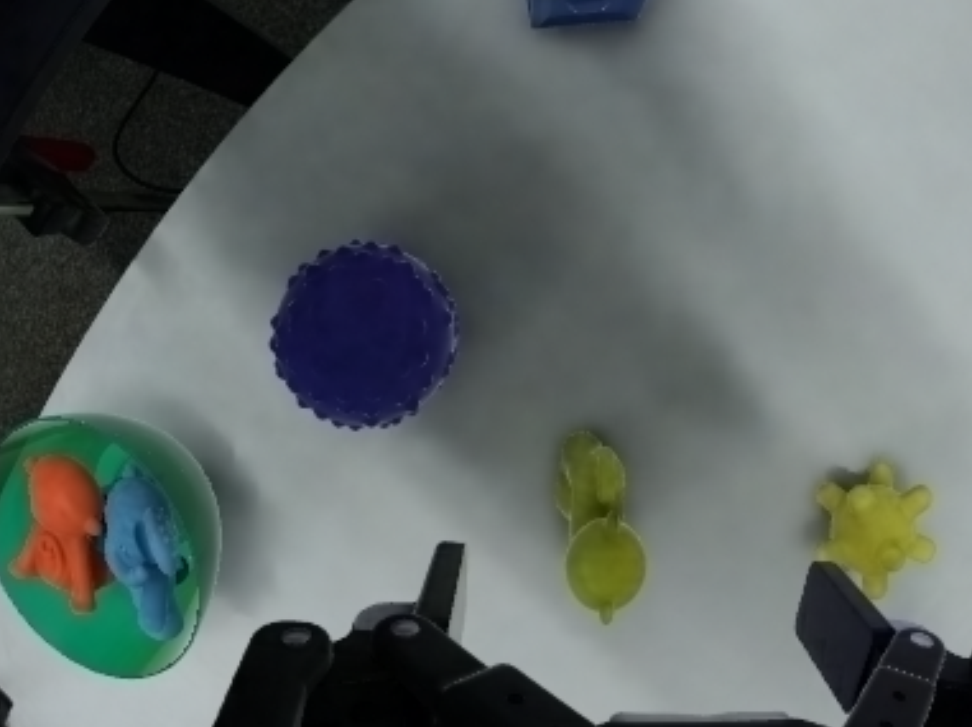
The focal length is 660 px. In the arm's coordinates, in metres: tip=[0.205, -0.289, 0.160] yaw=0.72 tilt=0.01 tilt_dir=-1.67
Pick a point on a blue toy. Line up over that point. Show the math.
Blue toy: pixel (144, 536)
Going straight down, the gripper lands at: (586, 403)
Gap right in the image ≈ -0.205 m
Gap up in the image ≈ -0.055 m
Image right, in the arm's axes = (cos(yaw), sin(yaw)) = (cos(0.72), sin(0.72)) = (0.752, 0.659)
Image up, in the arm's axes = (-sin(yaw), cos(yaw)) = (-0.659, 0.752)
Move = gap right × image right + gap up × image up = -0.205 × (0.752, 0.659) + (-0.055) × (-0.659, 0.752) = (-0.118, -0.176) m
New position = tip + move = (0.205, -0.289) + (-0.118, -0.176) = (0.087, -0.465) m
Length of the move = √((-0.118)² + (-0.176)²) = 0.212 m
Lined up before moving (within 0.02 m)? 0.212 ≥ 0.02, so no
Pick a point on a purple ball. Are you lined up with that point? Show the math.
Purple ball: pixel (391, 332)
Going straight down, the gripper lands at: (586, 403)
Gap right in the image ≈ -0.086 m
Gap up in the image ≈ 0.041 m
Image right, in the arm's axes = (cos(yaw), sin(yaw)) = (cos(0.72), sin(0.72)) = (0.752, 0.659)
Image up, in the arm's axes = (-sin(yaw), cos(yaw)) = (-0.659, 0.752)
Move = gap right × image right + gap up × image up = -0.086 × (0.752, 0.659) + 0.041 × (-0.659, 0.752) = (-0.092, -0.026) m
New position = tip + move = (0.205, -0.289) + (-0.092, -0.026) = (0.113, -0.315) m
Length of the move = √((-0.092)² + (-0.026)²) = 0.096 m
Lined up (within 0.02 m)? 0.096 ≥ 0.02, so no
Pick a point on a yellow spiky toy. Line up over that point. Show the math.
Yellow spiky toy: pixel (861, 526)
Going straight down, the gripper lands at: (586, 403)
Gap right in the image ≈ 0.147 m
Gap up in the image ≈ -0.042 m
Image right, in the arm's axes = (cos(yaw), sin(yaw)) = (cos(0.72), sin(0.72)) = (0.752, 0.659)
Image up, in the arm's axes = (-sin(yaw), cos(yaw)) = (-0.659, 0.752)
Move = gap right × image right + gap up × image up = 0.147 × (0.752, 0.659) + (-0.042) × (-0.659, 0.752) = (0.138, 0.065) m
New position = tip + move = (0.205, -0.289) + (0.138, 0.065) = (0.343, -0.224) m
Length of the move = √(0.138² + 0.065²) = 0.153 m
Lined up before moving (within 0.02 m)? 0.153 ≥ 0.02, so no
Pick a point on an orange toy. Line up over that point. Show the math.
Orange toy: pixel (67, 562)
Going straight down, the gripper lands at: (586, 403)
Gap right in the image ≈ -0.276 m
Gap up in the image ≈ -0.088 m
Image right, in the arm's axes = (cos(yaw), sin(yaw)) = (cos(0.72), sin(0.72)) = (0.752, 0.659)
Image up, in the arm's axes = (-sin(yaw), cos(yaw)) = (-0.659, 0.752)
Move = gap right × image right + gap up × image up = -0.276 × (0.752, 0.659) + (-0.088) × (-0.659, 0.752) = (-0.150, -0.248) m
New position = tip + move = (0.205, -0.289) + (-0.150, -0.248) = (0.055, -0.537) m
Length of the move = √((-0.150)² + (-0.248)²) = 0.290 m
Lined up before moving (within 0.02 m)? 0.290 ≥ 0.02, so no
